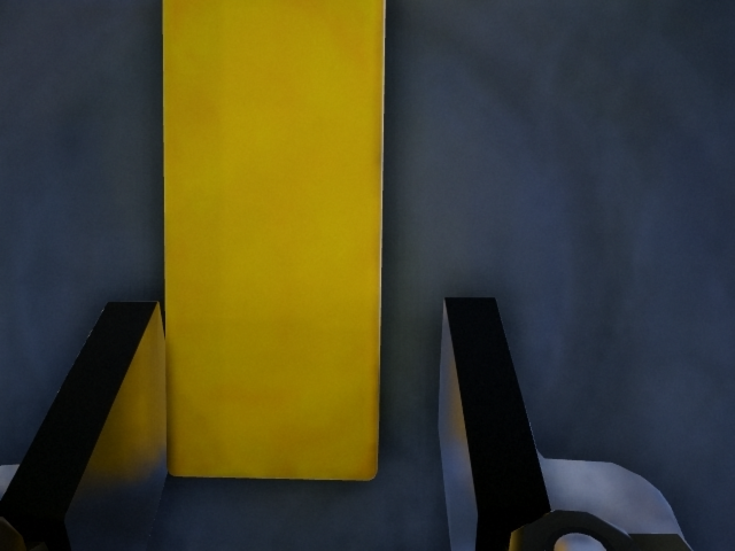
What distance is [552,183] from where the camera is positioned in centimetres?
12.4

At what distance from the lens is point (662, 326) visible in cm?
11.9

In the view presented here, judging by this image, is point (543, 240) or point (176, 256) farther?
point (543, 240)

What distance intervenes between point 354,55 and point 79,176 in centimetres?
5.4

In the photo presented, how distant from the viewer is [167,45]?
95mm

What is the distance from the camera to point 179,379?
0.099 metres

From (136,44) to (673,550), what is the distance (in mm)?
101

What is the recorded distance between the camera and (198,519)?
0.125m

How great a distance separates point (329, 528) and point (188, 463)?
3.4cm

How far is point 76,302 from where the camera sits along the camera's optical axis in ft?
0.411

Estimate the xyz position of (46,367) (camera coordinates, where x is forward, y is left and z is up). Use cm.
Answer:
(12.6, 5.0, -1.4)

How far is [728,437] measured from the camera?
11.1 cm

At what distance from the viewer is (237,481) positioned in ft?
0.411

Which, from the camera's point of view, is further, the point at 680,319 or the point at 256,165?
the point at 680,319

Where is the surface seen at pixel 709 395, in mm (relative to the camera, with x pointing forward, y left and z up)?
(114, -48, -17)

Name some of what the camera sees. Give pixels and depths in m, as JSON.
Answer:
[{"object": "yellow block", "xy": [302, 389], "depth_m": 0.098}]

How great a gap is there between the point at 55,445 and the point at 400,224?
62mm
